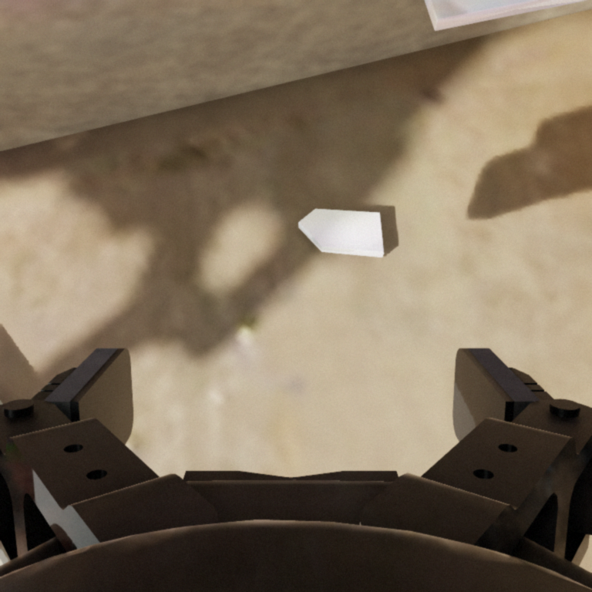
between the surface at (322,543) and the surface at (453,21) which is further from camera
A. the surface at (322,543) B. the surface at (453,21)

B.

how much behind the surface at (358,496) is the surface at (152,37)
A. 16.1 centimetres B. 9.1 centimetres

A.

Quick sanity check: the surface at (398,31) more than 18 centimetres out from the camera?
A. No B. Yes

B.

does the surface at (506,486) sit further than 20 centimetres away from the lens
A. No B. Yes

A.

distance from camera to the surface at (68,529)?
A. 7.2 centimetres B. 1.9 centimetres C. 3.7 centimetres

A.

What is the Euclidean distance between the surface at (152,37) and the surface at (68,529)?
A. 21.7 centimetres B. 38.7 centimetres C. 68.8 centimetres

A.

